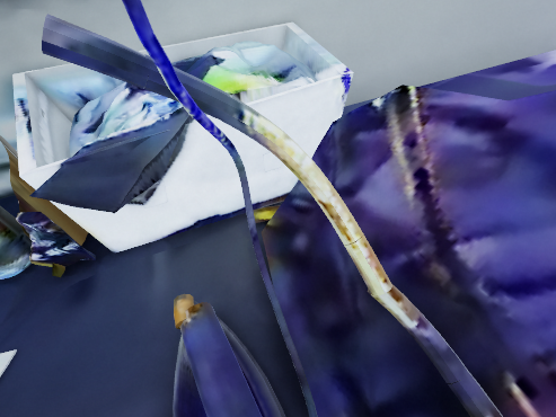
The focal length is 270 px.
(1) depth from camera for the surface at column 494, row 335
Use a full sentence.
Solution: As far as I can tell, the surface at column 494, row 335 is 22.9 cm from the camera.
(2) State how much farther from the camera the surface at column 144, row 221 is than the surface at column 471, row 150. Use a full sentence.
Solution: The offset in depth of the surface at column 144, row 221 relative to the surface at column 471, row 150 is 9.9 cm.
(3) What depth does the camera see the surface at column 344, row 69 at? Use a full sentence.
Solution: The range from the camera to the surface at column 344, row 69 is 39.9 cm.
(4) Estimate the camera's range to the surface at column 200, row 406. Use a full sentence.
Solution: The image puts the surface at column 200, row 406 at a depth of 25.6 cm.
